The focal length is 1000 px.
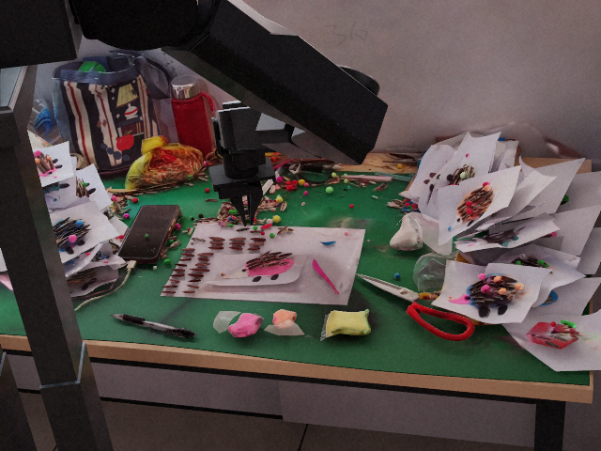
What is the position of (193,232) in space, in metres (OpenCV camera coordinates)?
(-0.186, 0.012, 1.745)

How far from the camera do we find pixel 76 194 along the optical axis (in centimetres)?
177.1

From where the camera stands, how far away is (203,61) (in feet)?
3.600

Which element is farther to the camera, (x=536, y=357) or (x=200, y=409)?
(x=200, y=409)

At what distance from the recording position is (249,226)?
1.745m

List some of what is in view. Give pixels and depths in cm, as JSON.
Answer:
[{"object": "hedgehog card", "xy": [482, 284], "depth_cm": 147.8}, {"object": "large white paper sheet", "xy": [343, 272], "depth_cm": 160.7}]

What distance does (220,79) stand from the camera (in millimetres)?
1144

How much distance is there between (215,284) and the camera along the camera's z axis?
1591 mm

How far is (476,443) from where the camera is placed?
90.19 inches

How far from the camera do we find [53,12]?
0.991m

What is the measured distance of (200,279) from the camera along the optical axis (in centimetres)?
162.4

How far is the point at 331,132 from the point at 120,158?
777mm

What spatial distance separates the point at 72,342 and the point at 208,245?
593 millimetres

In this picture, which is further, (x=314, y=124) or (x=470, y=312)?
(x=470, y=312)

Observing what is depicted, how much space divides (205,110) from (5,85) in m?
0.965

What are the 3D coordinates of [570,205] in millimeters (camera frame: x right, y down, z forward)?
(457, -34, 1694)

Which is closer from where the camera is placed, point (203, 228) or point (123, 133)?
point (203, 228)

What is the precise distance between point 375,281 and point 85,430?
21.92 inches
